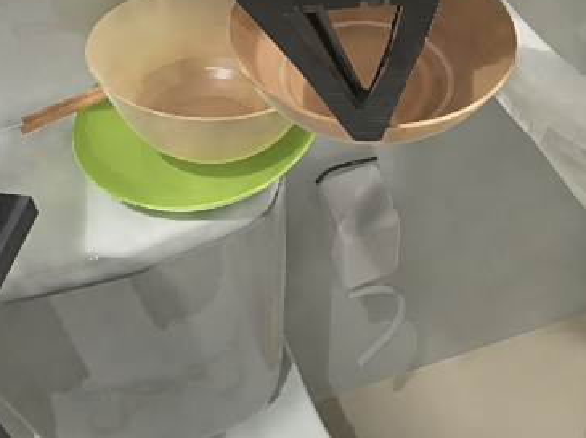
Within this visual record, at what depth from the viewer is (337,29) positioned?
373 millimetres

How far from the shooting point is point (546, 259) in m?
1.125

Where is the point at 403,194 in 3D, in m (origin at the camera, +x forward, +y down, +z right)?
(0.909, -0.030, 0.131)

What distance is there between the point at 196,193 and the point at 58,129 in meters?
0.152

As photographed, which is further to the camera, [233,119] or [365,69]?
[233,119]

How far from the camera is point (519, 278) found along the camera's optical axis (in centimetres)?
114.2

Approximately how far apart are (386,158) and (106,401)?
0.384 m

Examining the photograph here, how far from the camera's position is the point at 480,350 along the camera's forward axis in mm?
1267

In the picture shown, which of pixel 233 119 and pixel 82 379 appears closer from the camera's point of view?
pixel 233 119

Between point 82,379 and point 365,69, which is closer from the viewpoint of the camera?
point 365,69

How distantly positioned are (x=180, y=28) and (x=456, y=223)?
1.668ft

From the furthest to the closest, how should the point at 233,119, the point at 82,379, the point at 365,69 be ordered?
1. the point at 82,379
2. the point at 233,119
3. the point at 365,69

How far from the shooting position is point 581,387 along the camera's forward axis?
3.989ft

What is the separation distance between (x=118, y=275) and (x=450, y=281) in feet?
2.056

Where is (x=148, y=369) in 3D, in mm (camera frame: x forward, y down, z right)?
(672, 127, -123)

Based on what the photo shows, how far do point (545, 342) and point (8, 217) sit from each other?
3.568 feet

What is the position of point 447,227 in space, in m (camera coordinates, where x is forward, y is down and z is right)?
(0.986, 0.009, 0.197)

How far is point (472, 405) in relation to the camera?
3.968 ft

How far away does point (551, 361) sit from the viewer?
1247mm

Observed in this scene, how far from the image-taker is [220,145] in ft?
1.687

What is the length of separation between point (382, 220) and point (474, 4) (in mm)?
439

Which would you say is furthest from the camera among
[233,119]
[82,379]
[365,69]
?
[82,379]

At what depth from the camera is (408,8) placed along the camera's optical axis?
0.234m
